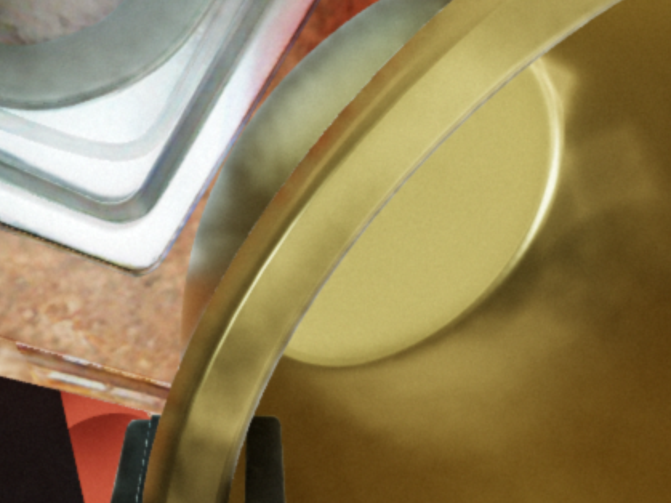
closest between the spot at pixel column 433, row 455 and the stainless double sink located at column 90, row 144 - the spot at pixel column 433, row 455
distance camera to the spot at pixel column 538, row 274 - 23.7 centimeters
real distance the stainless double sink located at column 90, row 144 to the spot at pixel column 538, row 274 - 22.3 centimeters
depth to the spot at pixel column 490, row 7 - 7.6 centimeters
